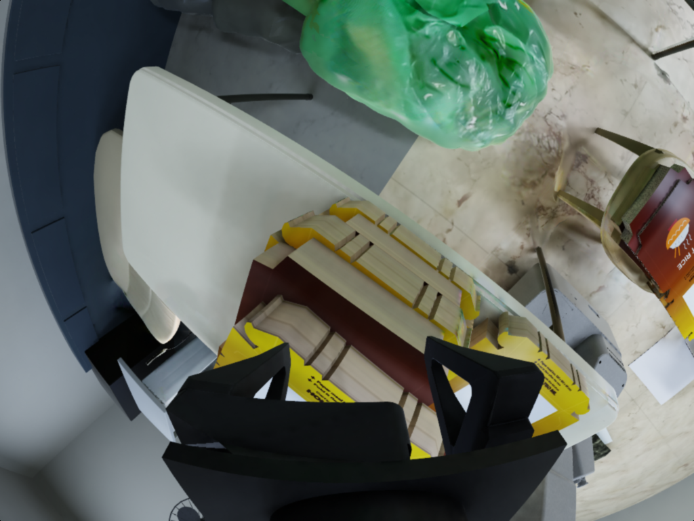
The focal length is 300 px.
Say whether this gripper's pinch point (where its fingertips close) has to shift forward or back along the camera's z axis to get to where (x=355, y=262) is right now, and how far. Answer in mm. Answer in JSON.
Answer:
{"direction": "forward", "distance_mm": 107}

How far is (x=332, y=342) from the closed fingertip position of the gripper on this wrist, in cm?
8.7

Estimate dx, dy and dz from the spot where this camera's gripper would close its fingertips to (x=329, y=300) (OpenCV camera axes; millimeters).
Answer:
(-20, -17, 80)

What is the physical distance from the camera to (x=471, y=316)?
0.331 m

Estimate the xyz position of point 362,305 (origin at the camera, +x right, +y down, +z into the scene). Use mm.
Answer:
(13, 36, 233)

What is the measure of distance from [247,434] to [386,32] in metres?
0.622

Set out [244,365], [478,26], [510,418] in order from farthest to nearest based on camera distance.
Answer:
[478,26], [244,365], [510,418]

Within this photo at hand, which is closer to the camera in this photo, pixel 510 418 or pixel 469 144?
pixel 510 418

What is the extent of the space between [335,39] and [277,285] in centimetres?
58.1

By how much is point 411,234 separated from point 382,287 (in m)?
0.119

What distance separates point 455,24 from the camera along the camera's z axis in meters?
0.408

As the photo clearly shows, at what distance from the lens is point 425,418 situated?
235 mm

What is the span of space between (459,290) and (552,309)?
52.8 cm

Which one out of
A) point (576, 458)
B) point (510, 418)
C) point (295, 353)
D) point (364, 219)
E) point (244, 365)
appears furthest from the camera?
point (576, 458)

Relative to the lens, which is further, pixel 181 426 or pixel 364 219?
pixel 364 219

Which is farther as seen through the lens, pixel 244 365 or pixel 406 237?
pixel 406 237

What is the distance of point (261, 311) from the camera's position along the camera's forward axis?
0.789ft

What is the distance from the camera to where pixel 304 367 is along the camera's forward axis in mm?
221

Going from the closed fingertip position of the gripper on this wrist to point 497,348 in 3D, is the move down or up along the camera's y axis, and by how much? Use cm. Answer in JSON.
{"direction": "down", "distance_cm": 6.0}

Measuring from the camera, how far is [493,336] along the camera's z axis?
340 mm

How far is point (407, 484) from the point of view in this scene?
2.06 inches

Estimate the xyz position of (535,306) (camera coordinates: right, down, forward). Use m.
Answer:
(0.600, 0.148, 0.815)

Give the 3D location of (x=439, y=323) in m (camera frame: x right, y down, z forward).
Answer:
(0.083, 0.056, 0.255)

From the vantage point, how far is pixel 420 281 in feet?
0.956

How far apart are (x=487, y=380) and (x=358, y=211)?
0.889 feet

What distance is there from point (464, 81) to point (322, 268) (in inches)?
20.79

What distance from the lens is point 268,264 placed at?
0.255 m
